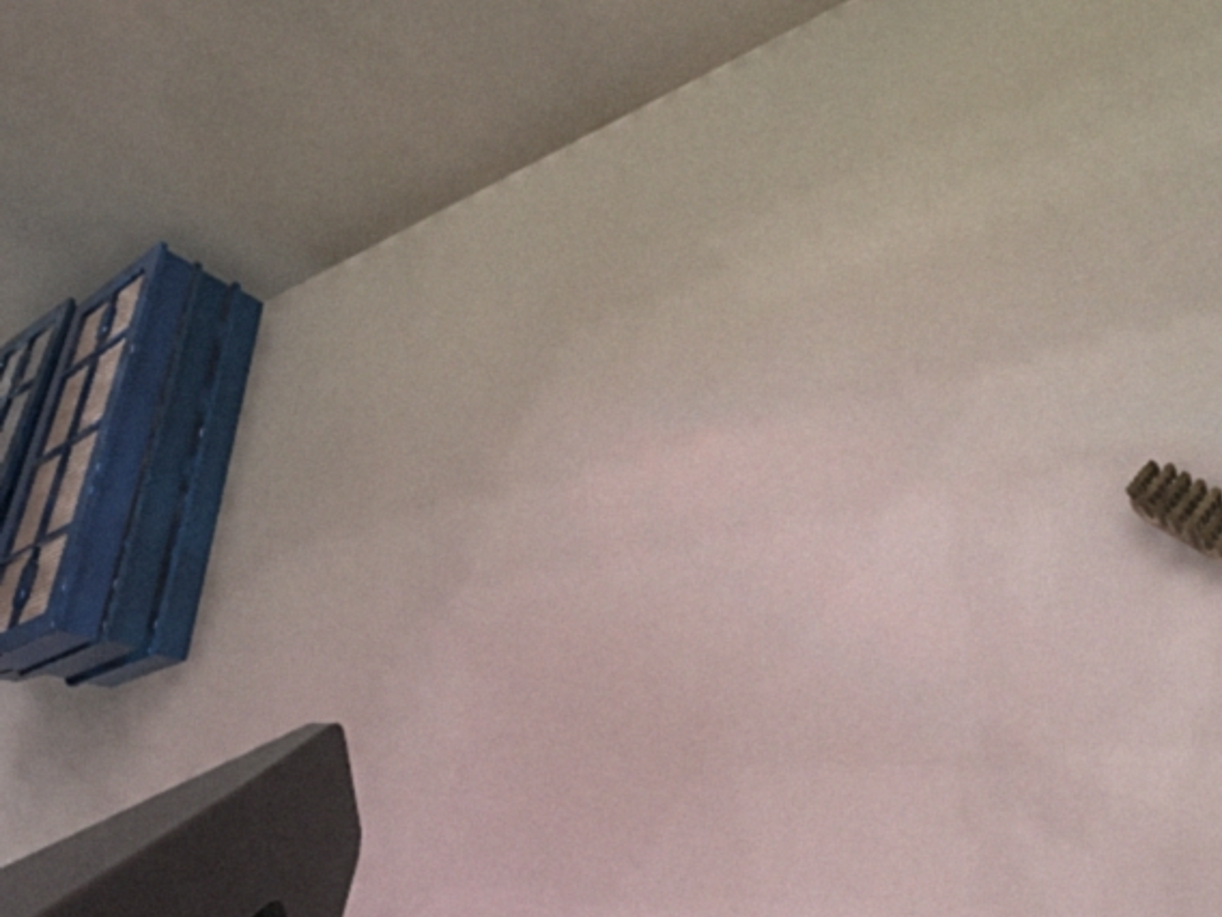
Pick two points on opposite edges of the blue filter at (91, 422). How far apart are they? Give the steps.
True size ≈ 20.8 cm
Endpoints: (27, 667), (134, 260)
Size in pixels = √((134 − 27)² + (667 − 260)²) = 421 px
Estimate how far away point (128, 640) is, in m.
0.38
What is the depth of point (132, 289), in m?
0.46
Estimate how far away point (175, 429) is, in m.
0.43
